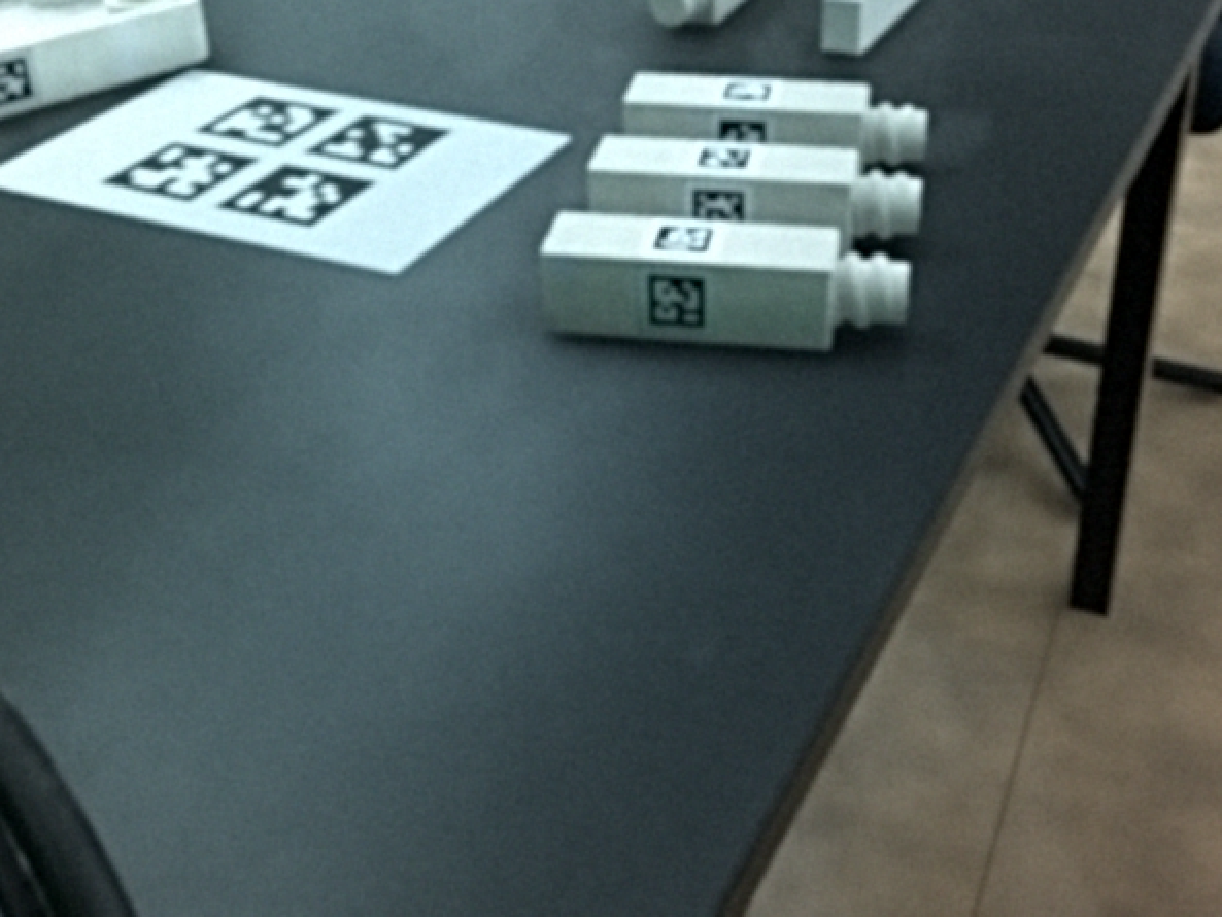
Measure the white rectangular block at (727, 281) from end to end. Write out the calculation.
Real span ≈ 12.5 cm
Opposite edges: (542, 269), (906, 294)
Apparent span = √((906 − 542)² + (294 − 269)²) = 365 px
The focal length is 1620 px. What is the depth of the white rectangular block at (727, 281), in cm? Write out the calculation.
Depth = focal length × real span / apparent span = 1620 × 12.5 / 365 = 55.5 cm
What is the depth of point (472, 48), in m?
0.821
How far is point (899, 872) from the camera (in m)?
1.289
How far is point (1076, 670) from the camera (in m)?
1.493
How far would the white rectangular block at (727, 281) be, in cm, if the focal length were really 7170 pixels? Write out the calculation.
Depth = focal length × real span / apparent span = 7170 × 12.5 / 365 = 245.5 cm
